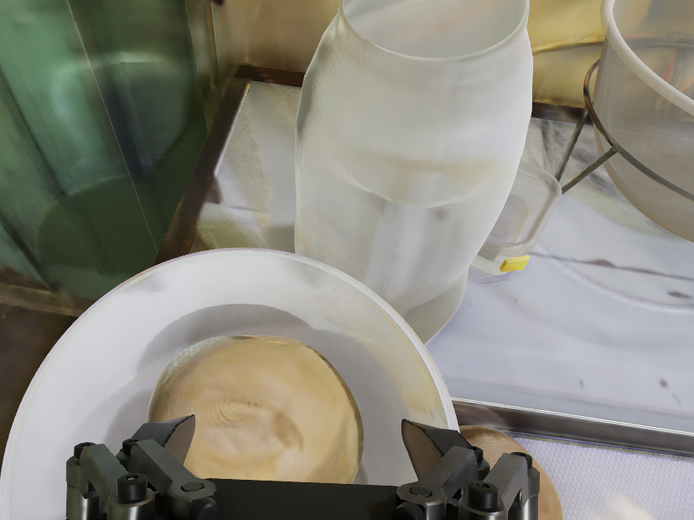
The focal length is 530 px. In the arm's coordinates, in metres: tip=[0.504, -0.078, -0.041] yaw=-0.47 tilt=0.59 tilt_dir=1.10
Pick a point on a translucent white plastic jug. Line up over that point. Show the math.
Translucent white plastic jug: at (428, 70)
Going straight down, the gripper lands at: (296, 452)
Gap right in the picture: about 0.060 m
Gap up in the picture: about 0.146 m
Picture right, in the arm's axes = (cos(yaw), sin(yaw)) = (cos(-0.47), sin(-0.47)) = (0.892, -0.453)
Picture up, in the arm's axes = (-sin(yaw), cos(yaw)) = (0.453, 0.892)
Move = gap right * picture right + gap up * picture up = 0.060 * (0.892, -0.453) + 0.146 * (0.453, 0.892) = (0.120, 0.103) m
New position = tip + move = (0.504, -0.078) + (0.120, 0.103) = (0.624, 0.025) m
Length of the move = sqrt(0.120^2 + 0.103^2) = 0.158 m
Lined up to begin with (within 0.02 m)? 0.158 >= 0.02, so no
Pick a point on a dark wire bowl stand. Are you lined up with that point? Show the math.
Dark wire bowl stand: at (592, 114)
Going straight down, the gripper lands at: (296, 452)
Gap right in the picture: about 0.279 m
Gap up in the picture: about 0.323 m
Picture right, in the arm's axes = (cos(yaw), sin(yaw)) = (cos(-0.47), sin(-0.47)) = (0.892, -0.453)
Picture up, in the arm's axes = (-sin(yaw), cos(yaw)) = (0.453, 0.892)
Move = gap right * picture right + gap up * picture up = 0.279 * (0.892, -0.453) + 0.323 * (0.453, 0.892) = (0.395, 0.162) m
New position = tip + move = (0.504, -0.078) + (0.395, 0.162) = (0.899, 0.084) m
Length of the move = sqrt(0.395^2 + 0.162^2) = 0.427 m
Lined up (within 0.02 m)? 0.427 >= 0.02, so no
